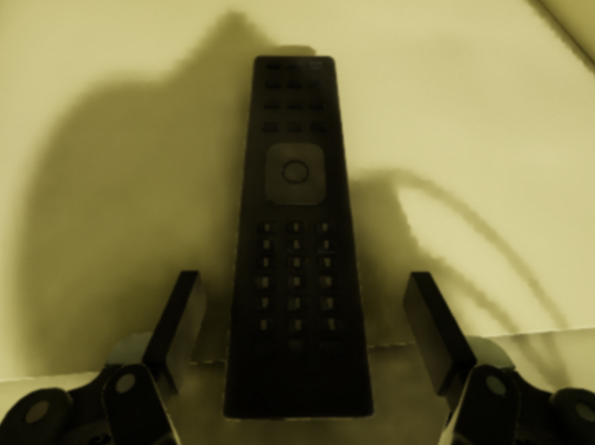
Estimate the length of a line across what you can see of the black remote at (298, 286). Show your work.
Physical size ≈ 17.7 cm
Edges: (298, 54), (298, 419)
Size in pixels = 419 - 54 = 365 px
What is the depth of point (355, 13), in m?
0.26
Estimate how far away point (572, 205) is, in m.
0.17
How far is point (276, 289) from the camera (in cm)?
11.7
